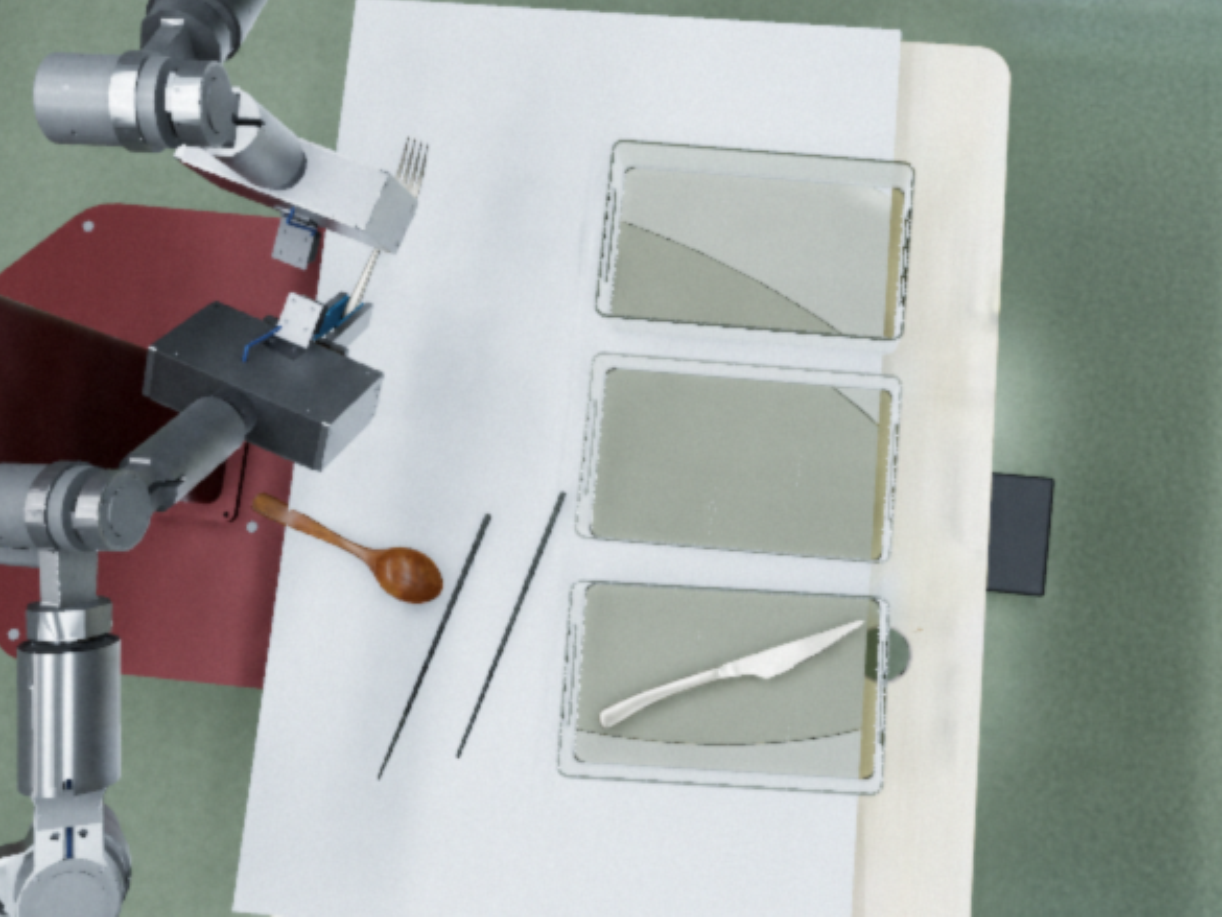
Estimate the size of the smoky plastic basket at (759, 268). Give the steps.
True size ≈ 27.0 cm
Edge pixels: (601, 233), (908, 258)
Size in the image = √((908 - 601)² + (258 - 233)²) = 308 px
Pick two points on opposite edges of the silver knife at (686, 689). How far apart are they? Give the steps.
True size ≈ 21.6 cm
Edge pixels: (597, 719), (843, 639)
Size in the image = √((843 - 597)² + (719 - 639)²) = 259 px
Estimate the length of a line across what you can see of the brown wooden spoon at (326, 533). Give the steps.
True size ≈ 18.4 cm
Edge pixels: (255, 498), (440, 591)
Size in the image = √((440 - 255)² + (591 - 498)²) = 207 px
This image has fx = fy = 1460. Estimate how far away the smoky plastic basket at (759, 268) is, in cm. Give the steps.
Depth = focal length · true size / size in the image = 1460 · 27.0 / 308 = 128.0 cm
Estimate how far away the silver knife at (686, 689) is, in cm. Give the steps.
Depth = focal length · true size / size in the image = 1460 · 21.6 / 259 = 121.8 cm
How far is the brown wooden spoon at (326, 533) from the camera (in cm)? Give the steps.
Depth = focal length · true size / size in the image = 1460 · 18.4 / 207 = 129.8 cm
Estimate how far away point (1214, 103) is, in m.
1.97
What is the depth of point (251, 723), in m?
1.86
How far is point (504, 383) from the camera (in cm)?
128.6
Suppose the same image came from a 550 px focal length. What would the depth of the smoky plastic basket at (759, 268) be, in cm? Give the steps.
Depth = focal length · true size / size in the image = 550 · 27.0 / 308 = 48.2 cm
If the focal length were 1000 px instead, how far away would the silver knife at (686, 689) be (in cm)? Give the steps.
Depth = focal length · true size / size in the image = 1000 · 21.6 / 259 = 83.4 cm
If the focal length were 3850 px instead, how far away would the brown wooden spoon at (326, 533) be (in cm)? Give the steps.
Depth = focal length · true size / size in the image = 3850 · 18.4 / 207 = 342.2 cm
